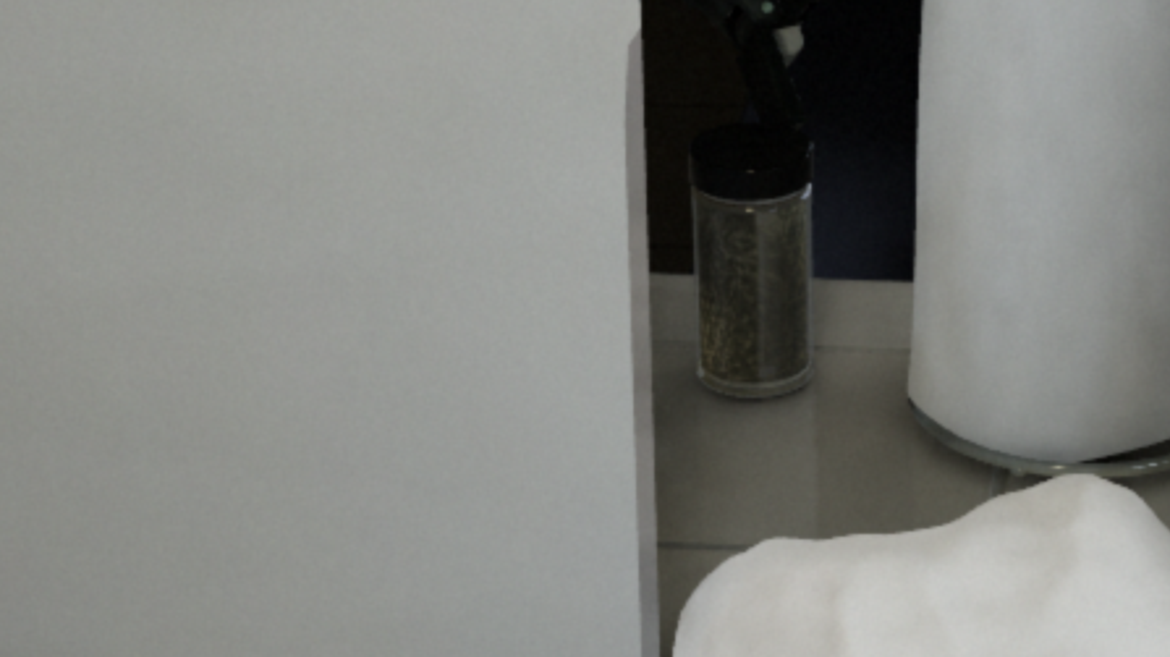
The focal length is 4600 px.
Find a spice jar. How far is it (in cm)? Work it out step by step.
Location: (742, 236)
Edge pixels: (693, 292), (813, 289)
Span in the image = sqrt((813 - 693)^2 + (292 - 289)^2) = 120 px
Physical span: about 4.2 cm
Distance = focal length * physical span / span in the image = 4600 * 4.2 / 120 = 161.0 cm
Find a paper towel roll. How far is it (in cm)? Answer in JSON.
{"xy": [1022, 352], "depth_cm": 155.4}
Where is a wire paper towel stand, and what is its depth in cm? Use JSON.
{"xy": [1019, 464], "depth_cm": 156.7}
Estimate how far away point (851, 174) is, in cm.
301.7
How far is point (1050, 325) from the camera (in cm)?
154.7
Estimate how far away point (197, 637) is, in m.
1.243
